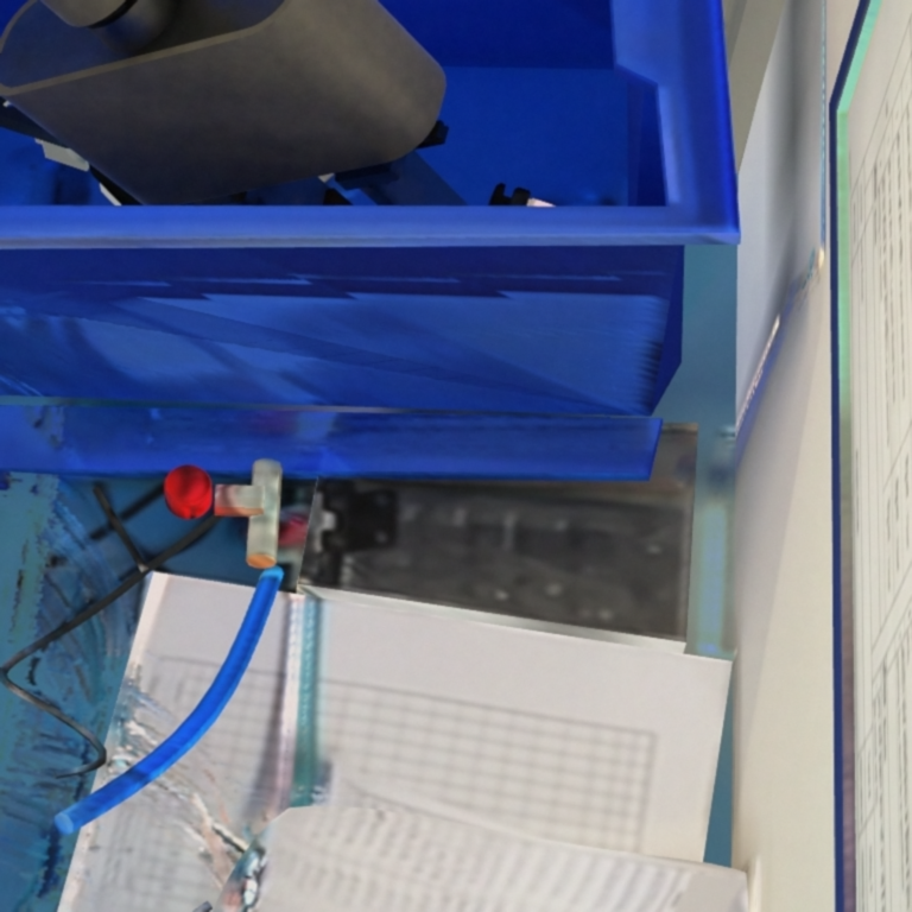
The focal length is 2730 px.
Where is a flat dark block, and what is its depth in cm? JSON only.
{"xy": [641, 533], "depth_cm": 107.6}
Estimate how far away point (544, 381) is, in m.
1.051
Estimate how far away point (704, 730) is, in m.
1.043
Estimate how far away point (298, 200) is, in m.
1.058
